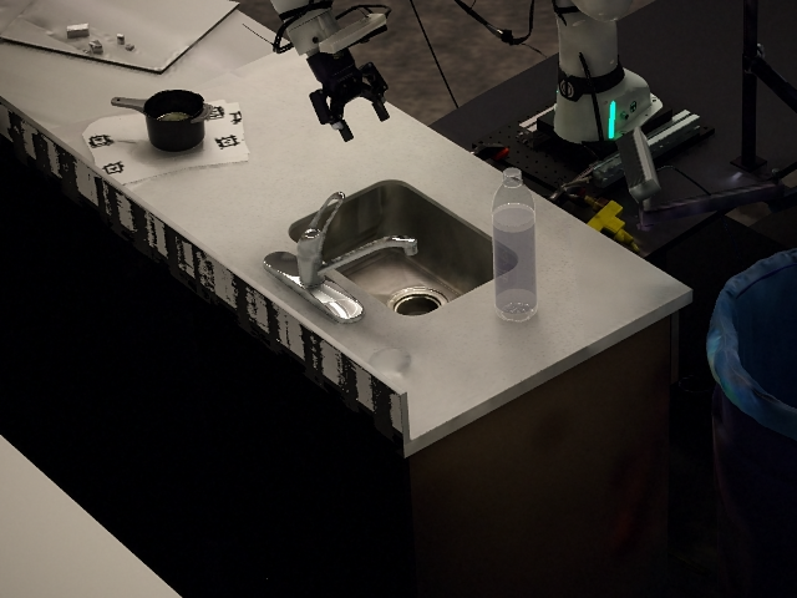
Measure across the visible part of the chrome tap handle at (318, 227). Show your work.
Actual size ≈ 13.3 cm
Edges: (304, 266), (330, 195)
Size in pixels = √((330 − 304)² + (266 − 195)²) = 76 px
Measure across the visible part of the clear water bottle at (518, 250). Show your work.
Actual size ≈ 7.2 cm
Edges: (493, 252), (536, 250)
Size in pixels = √((536 − 493)² + (252 − 250)²) = 43 px
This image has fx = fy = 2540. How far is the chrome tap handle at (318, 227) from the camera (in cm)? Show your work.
Distance = focal length × actual size / size in pixels = 2540 × 13.3 / 76 = 444.5 cm
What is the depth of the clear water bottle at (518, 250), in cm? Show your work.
Distance = focal length × actual size / size in pixels = 2540 × 7.2 / 43 = 425.3 cm
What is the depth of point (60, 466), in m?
5.345
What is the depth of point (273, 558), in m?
5.070
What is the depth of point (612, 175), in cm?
486.2
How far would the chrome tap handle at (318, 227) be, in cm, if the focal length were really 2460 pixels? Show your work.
Distance = focal length × actual size / size in pixels = 2460 × 13.3 / 76 = 430.5 cm
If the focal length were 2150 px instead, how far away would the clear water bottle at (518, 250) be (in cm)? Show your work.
Distance = focal length × actual size / size in pixels = 2150 × 7.2 / 43 = 360.0 cm
